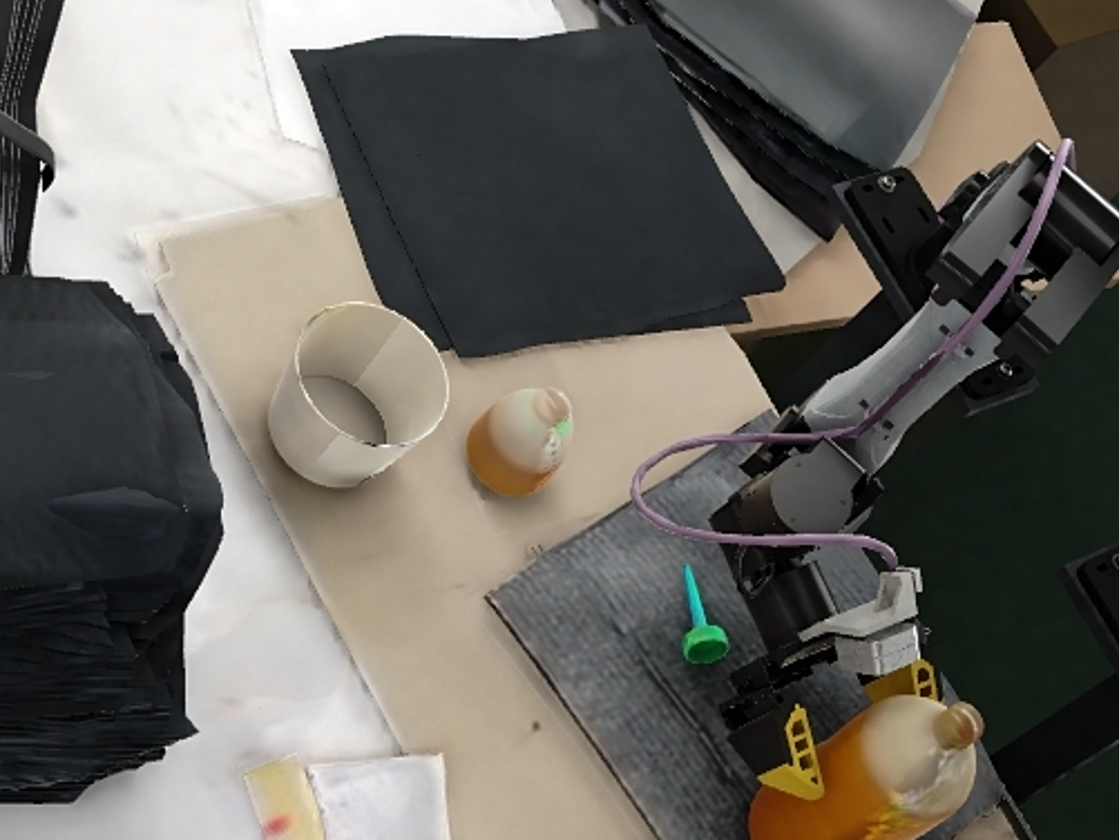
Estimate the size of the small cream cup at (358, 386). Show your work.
Physical size ≈ 12.9 cm
Opposite edges: (285, 460), (417, 328)
Apparent size = √((417 - 285)² + (460 - 328)²) = 187 px
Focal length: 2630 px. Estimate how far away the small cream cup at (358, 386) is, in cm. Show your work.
Depth = focal length × physical size / apparent size = 2630 × 12.9 / 187 = 181.4 cm
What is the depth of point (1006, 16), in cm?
270.2
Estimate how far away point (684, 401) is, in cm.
200.3
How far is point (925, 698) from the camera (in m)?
1.726
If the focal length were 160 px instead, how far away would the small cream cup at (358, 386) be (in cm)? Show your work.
Depth = focal length × physical size / apparent size = 160 × 12.9 / 187 = 11.0 cm
